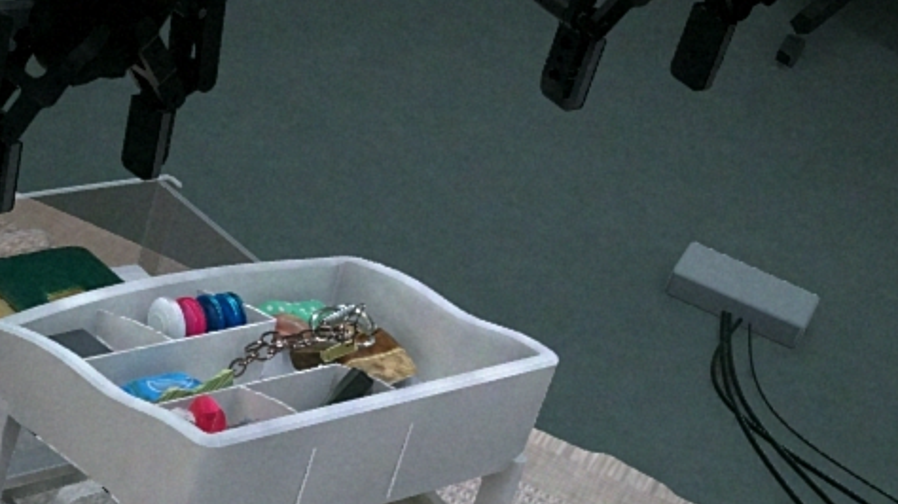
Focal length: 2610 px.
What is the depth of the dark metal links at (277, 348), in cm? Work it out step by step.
Actual span ≈ 6.0 cm
Endpoints: (231, 362), (358, 324)
Span in pixels = sqrt((358 - 231)^2 + (362 - 324)^2) = 133 px
Distance = focal length * actual span / span in pixels = 2610 * 6.0 / 133 = 117.7 cm
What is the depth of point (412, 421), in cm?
111.5
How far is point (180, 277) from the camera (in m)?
1.198
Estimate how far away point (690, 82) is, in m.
1.236
